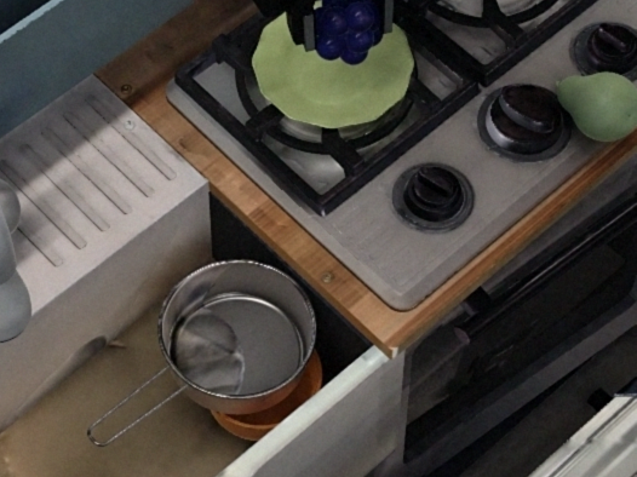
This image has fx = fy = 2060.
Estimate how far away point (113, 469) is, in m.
1.268
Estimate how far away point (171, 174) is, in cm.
127.4
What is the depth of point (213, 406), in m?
1.224
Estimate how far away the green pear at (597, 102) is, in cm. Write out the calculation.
True size ≈ 4.1 cm
Endpoints: (594, 74), (603, 141)
Apparent size = sqrt((603 - 594)^2 + (141 - 74)^2) = 68 px
Depth = focal length * true size / apparent size = 2060 * 4.1 / 68 = 124.2 cm
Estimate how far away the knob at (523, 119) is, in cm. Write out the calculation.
True size ≈ 4.7 cm
Endpoints: (485, 119), (563, 119)
Apparent size = 563 - 485 = 78 px
Depth = focal length * true size / apparent size = 2060 * 4.7 / 78 = 124.1 cm
